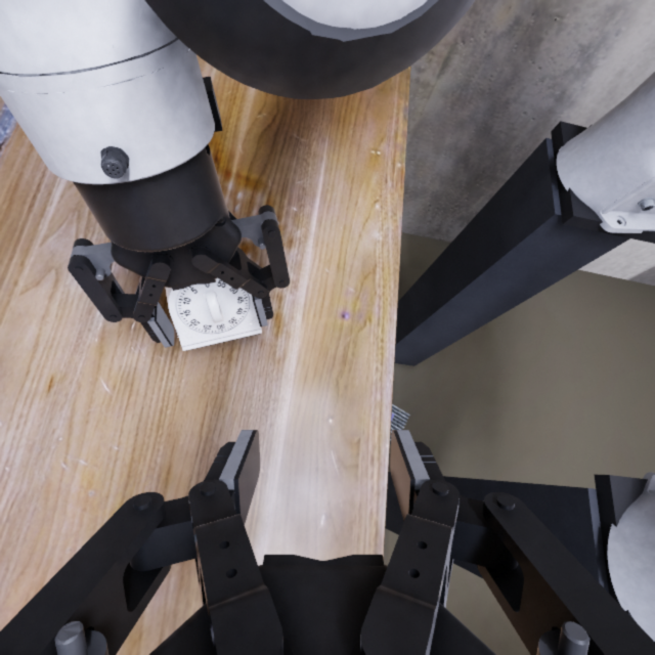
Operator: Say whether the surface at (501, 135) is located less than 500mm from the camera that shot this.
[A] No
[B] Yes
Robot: A
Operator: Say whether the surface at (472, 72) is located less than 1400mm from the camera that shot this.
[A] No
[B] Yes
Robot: B
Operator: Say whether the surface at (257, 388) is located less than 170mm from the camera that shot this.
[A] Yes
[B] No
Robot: B
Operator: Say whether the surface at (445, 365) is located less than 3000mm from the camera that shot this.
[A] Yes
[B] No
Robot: A
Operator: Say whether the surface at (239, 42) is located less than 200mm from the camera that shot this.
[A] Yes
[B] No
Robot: A
